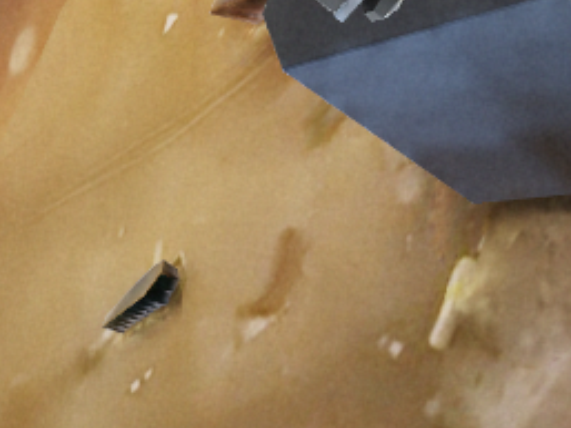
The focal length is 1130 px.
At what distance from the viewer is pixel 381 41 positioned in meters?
0.712

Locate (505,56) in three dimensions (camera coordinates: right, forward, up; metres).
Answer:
(0.132, 0.673, 0.095)

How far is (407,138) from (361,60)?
106mm

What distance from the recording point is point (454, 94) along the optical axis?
0.740 meters

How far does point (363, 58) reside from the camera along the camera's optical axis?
2.427 feet

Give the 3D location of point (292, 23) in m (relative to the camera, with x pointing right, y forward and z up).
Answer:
(0.005, 0.819, 0.138)

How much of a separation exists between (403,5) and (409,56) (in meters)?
0.032

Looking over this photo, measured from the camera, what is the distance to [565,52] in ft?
2.114

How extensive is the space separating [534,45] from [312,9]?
0.205 meters

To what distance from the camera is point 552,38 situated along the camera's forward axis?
2.088 ft

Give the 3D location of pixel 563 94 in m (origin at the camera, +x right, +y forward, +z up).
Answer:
(0.172, 0.690, 0.074)

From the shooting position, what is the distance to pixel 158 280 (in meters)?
1.248

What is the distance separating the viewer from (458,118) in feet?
2.530

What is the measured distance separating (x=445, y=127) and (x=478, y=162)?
0.170ft

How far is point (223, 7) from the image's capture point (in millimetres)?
1361

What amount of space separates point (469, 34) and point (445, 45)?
0.082 feet

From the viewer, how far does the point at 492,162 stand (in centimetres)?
81.8
